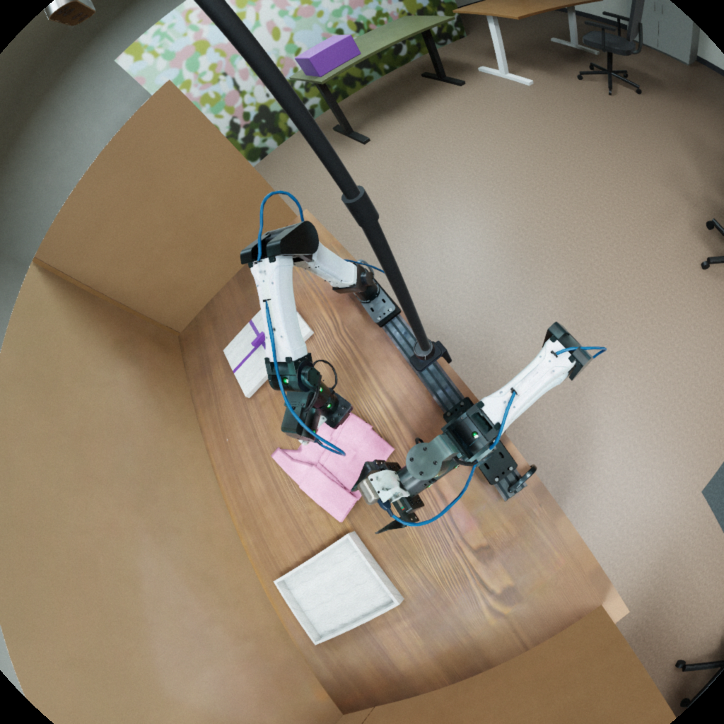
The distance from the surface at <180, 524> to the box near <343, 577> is 18.4 in.
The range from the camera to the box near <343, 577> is 28.3 in.
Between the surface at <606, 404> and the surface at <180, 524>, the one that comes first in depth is the surface at <180, 524>.
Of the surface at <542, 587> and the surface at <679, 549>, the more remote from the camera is the surface at <679, 549>.
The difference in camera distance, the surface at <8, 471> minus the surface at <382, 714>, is -4.9 in.
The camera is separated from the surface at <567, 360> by 18.6 in.
